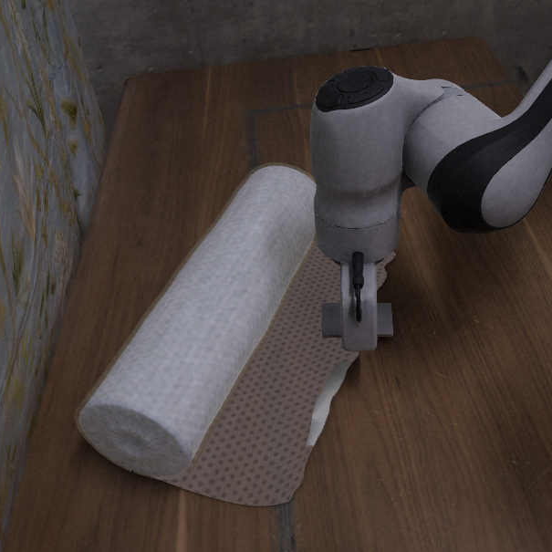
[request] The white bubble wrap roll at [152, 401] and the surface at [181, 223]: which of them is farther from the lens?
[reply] The surface at [181, 223].
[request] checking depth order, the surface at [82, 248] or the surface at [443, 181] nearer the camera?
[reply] The surface at [443, 181].
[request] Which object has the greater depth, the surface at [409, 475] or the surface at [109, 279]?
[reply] The surface at [109, 279].
